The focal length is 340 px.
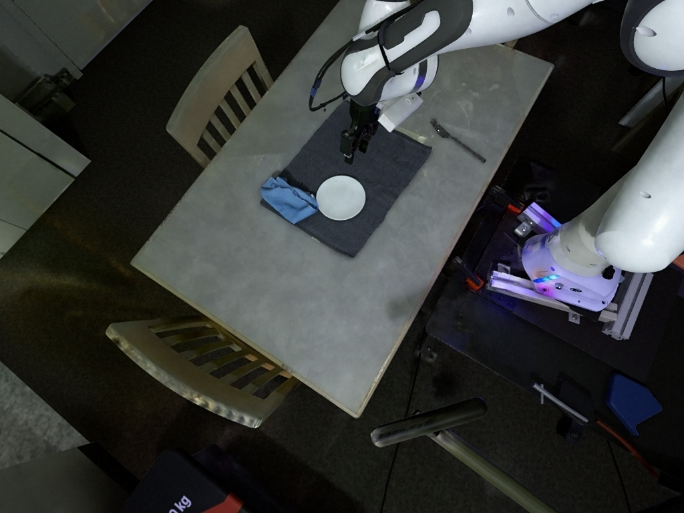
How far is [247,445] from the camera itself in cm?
149.0

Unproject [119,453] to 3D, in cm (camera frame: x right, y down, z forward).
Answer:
(-98.3, 87.0, 151.2)

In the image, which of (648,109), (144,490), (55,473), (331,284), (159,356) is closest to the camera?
(159,356)

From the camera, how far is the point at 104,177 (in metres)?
1.942

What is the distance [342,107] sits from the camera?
107.0 centimetres

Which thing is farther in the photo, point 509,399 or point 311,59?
point 509,399

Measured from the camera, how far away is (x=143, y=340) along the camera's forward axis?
0.794 m

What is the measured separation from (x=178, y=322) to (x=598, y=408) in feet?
3.606

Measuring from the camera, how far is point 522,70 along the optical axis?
1.073 meters

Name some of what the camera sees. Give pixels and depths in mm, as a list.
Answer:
- blue pentagonal slab [627,403]: 783 mm
- wooden chair [218,81]: 1038 mm
- blue cloth [292,201]: 957 mm
- white plate [351,200]: 965 mm

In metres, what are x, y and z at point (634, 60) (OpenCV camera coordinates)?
(0.277, -0.186, 0.324)

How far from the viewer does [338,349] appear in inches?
33.79

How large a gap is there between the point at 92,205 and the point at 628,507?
2858 millimetres

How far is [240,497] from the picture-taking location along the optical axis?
110.4cm

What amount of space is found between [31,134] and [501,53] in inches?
82.55

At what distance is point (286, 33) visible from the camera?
2.178 m

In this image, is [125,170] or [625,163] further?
[125,170]

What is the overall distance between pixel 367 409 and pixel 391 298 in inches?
32.91
